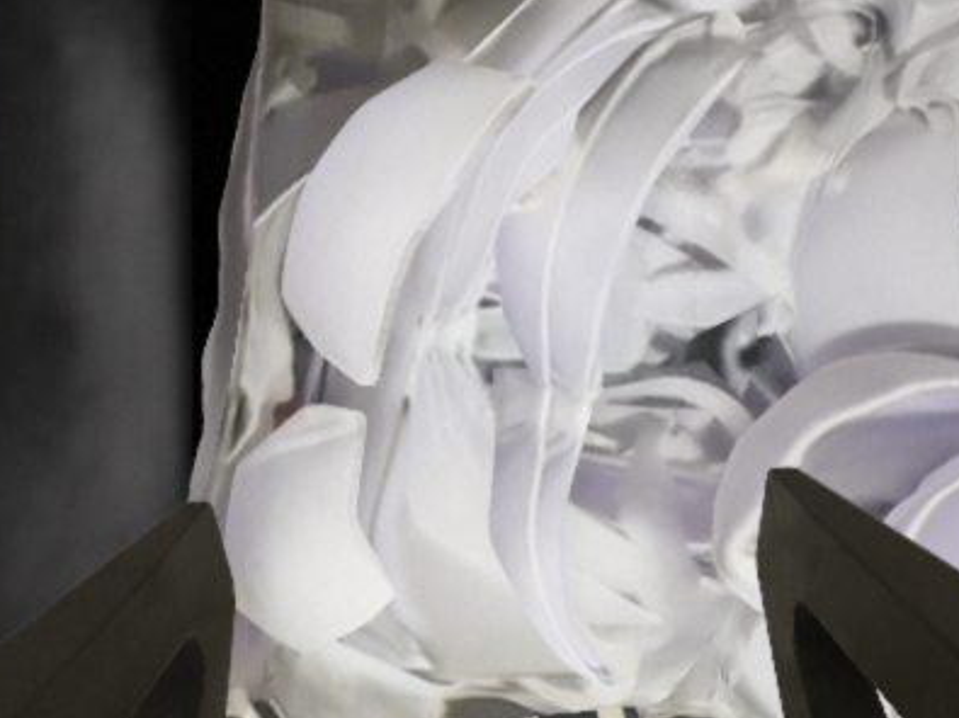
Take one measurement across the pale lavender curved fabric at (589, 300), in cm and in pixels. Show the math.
Physical size ≈ 19.4 cm
Opposite edges: (526, 612), (643, 41)
Apparent size = √((643 − 526)² + (612 − 41)²) = 583 px
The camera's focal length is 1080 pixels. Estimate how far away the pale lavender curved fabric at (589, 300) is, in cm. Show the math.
Distance from the camera = focal length × physical size / apparent size = 1080 × 19.4 / 583 = 35.9 cm
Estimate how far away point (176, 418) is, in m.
0.530
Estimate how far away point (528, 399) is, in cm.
37.8
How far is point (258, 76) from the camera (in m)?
0.394
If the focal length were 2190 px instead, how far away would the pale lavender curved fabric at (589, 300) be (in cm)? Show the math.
Distance from the camera = focal length × physical size / apparent size = 2190 × 19.4 / 583 = 72.9 cm
